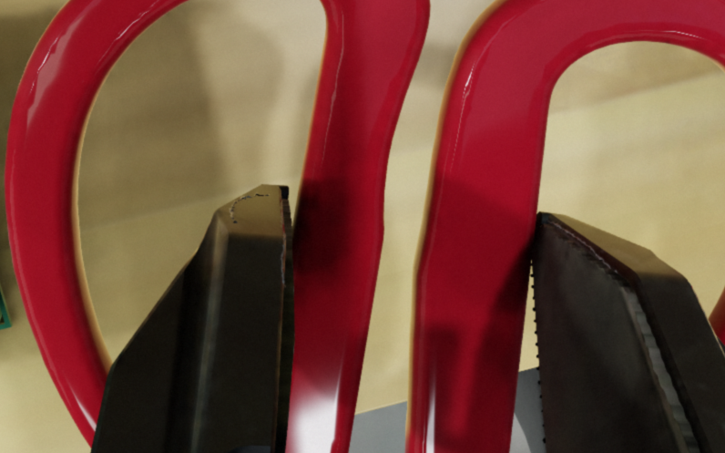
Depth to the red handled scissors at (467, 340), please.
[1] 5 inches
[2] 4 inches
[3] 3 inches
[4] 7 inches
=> 1
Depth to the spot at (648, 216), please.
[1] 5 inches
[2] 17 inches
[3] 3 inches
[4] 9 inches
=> 4
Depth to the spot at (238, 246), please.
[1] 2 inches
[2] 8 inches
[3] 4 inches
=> 3
